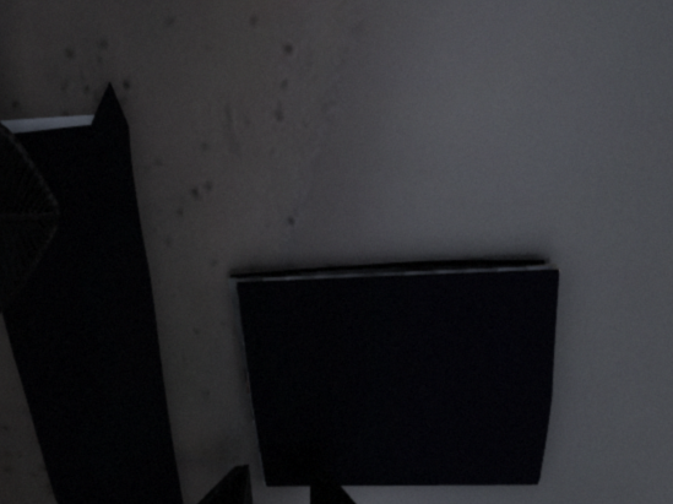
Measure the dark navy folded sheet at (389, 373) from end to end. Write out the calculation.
True span: about 10.5 cm
Endpoints: (245, 374), (552, 372)
Span in the image = sqrt((552 - 245)^2 + (374 - 372)^2) = 307 px
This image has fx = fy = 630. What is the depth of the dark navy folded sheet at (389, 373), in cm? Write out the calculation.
Distance from the camera = focal length * true span / span in the image = 630 * 10.5 / 307 = 21.5 cm
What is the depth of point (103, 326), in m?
0.232
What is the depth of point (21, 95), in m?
0.204
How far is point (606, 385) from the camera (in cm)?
22.2
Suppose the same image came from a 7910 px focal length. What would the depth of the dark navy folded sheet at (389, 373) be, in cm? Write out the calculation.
Distance from the camera = focal length * true span / span in the image = 7910 * 10.5 / 307 = 270.5 cm
